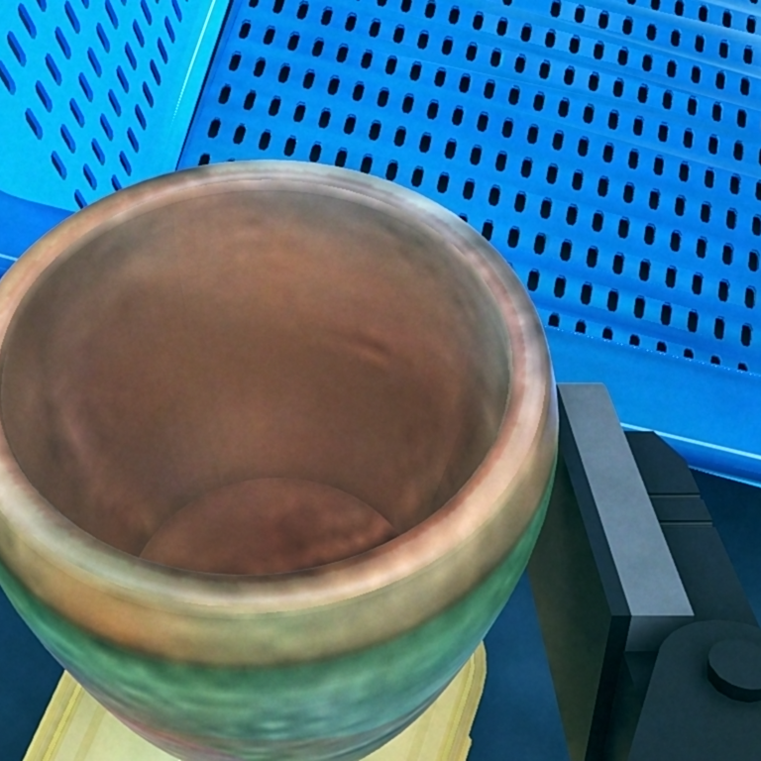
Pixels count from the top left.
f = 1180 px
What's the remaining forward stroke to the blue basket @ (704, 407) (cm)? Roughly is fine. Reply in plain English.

Counting only the direction the gripper points, the blue basket @ (704, 407) is ahead of the jaw tips by 7 cm.

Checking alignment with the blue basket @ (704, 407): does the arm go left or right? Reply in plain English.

To center on the blue basket @ (704, 407), the arm must translate right.

